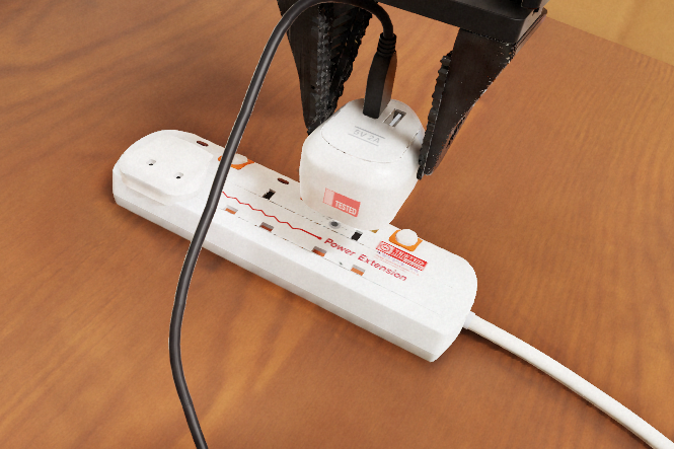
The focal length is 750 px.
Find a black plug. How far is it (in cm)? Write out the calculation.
Location: (382, 95)
Opposite edges: (373, 118), (388, 38)
Span in pixels = sqrt((388 - 373)^2 + (118 - 38)^2) = 81 px
Actual span: about 3.6 cm
Depth = focal length * actual span / span in pixels = 750 * 3.6 / 81 = 33.3 cm
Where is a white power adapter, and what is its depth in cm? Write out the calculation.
Location: (359, 169)
Opposite edges: (349, 225), (367, 116)
Span in pixels = sqrt((367 - 349)^2 + (225 - 116)^2) = 110 px
Actual span: about 5.0 cm
Depth = focal length * actual span / span in pixels = 750 * 5.0 / 110 = 34.1 cm
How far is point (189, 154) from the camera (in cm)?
41.8
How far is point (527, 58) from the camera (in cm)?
61.8
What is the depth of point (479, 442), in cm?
35.4
